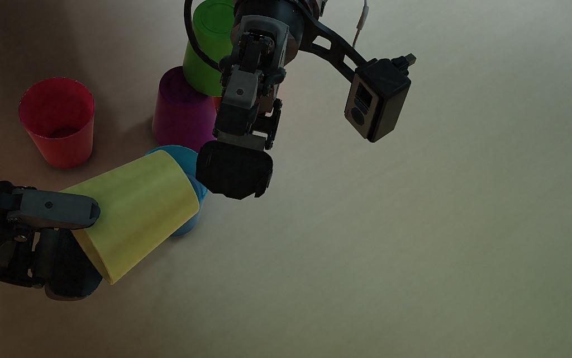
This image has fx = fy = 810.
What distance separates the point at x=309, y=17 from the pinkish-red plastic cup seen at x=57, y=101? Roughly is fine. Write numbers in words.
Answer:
thirty-three centimetres
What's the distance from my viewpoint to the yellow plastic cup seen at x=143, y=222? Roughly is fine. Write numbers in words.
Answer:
fifty-five centimetres
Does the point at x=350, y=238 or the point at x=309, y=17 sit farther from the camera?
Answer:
the point at x=350, y=238
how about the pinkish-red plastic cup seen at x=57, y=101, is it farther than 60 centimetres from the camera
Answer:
yes
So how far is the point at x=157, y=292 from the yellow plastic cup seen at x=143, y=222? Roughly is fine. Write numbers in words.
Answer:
twenty-nine centimetres
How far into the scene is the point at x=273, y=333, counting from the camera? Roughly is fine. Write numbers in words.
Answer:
eighty-one centimetres
